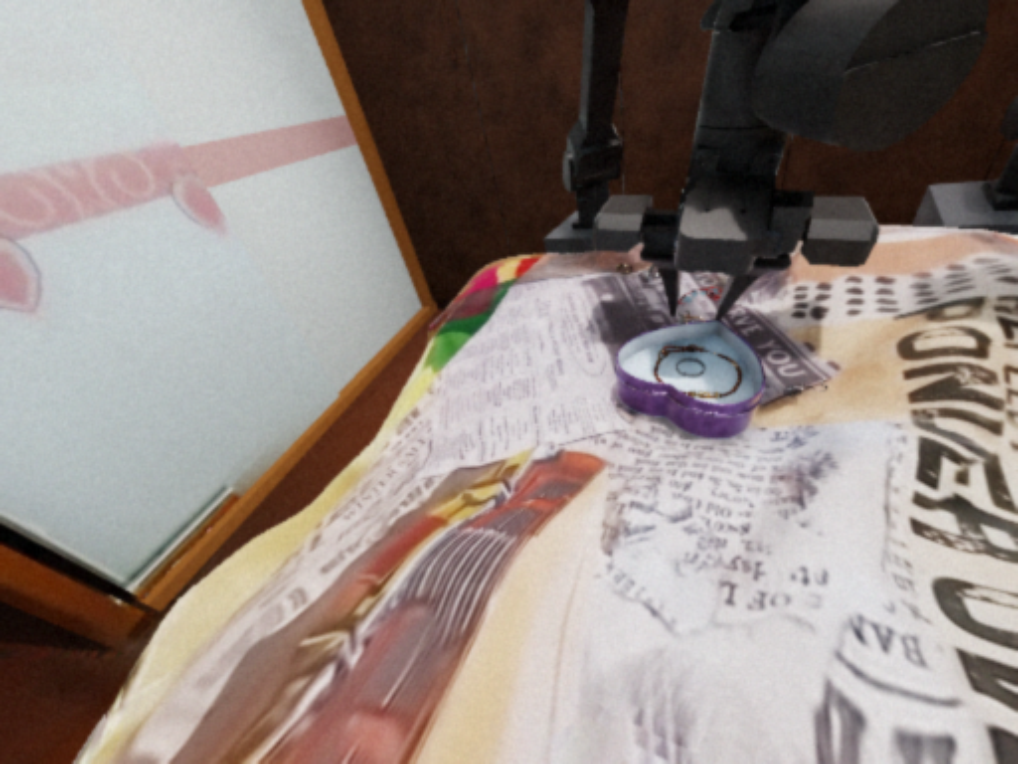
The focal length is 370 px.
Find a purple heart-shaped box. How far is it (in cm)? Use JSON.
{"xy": [671, 406], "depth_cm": 28.2}
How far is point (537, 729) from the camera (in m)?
0.167
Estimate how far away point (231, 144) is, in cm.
109.3
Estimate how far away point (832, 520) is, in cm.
17.6
